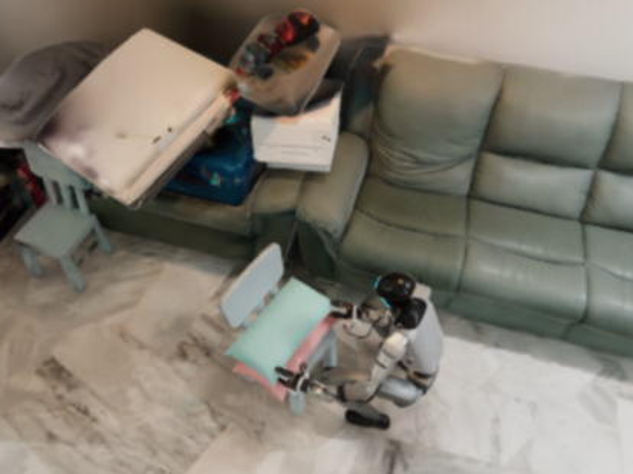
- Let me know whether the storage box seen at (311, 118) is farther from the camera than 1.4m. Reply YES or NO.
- YES
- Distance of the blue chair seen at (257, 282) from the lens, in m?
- 2.32m
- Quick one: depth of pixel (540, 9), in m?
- 2.54m
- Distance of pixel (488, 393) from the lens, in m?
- 2.65m
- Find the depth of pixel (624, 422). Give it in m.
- 2.58m
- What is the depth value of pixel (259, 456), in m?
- 2.43m
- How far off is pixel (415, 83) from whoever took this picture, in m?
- 2.67m
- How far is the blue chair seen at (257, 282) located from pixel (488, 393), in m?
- 1.22m
